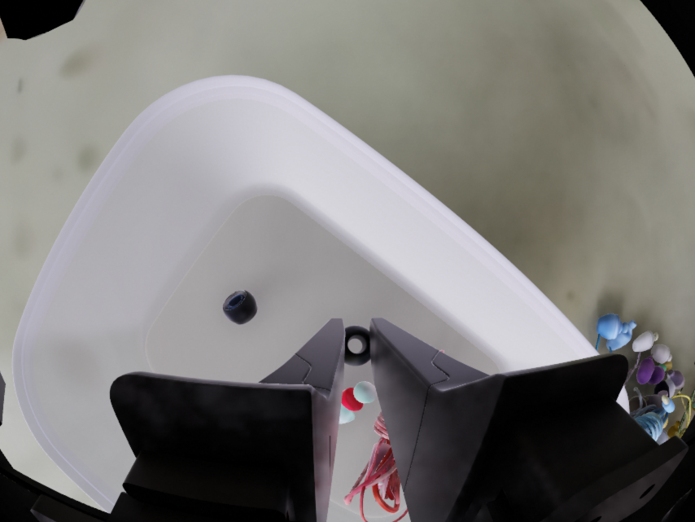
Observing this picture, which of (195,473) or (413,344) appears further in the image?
(413,344)

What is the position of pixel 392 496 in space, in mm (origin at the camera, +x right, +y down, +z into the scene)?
(17, 83, 95)

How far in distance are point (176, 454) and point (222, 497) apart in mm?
11

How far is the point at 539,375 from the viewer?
0.122 feet

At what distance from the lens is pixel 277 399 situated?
3.5cm

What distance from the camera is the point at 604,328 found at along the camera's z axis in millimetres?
127

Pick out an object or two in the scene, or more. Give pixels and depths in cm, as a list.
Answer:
- blue earphones (613, 325): 12.4 cm

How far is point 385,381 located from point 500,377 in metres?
0.05

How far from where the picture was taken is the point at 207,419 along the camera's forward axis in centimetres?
3.6

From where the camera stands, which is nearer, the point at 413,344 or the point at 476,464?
the point at 476,464

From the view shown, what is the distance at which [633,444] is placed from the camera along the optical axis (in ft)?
0.10

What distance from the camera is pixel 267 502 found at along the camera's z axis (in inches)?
1.30

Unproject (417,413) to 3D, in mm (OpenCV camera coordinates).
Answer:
(15, 33, 64)

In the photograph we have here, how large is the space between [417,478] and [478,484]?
22 mm

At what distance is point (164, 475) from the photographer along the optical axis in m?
0.03

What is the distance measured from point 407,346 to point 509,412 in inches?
1.68

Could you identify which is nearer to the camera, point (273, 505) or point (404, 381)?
point (273, 505)

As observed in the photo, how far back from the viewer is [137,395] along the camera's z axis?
34 millimetres
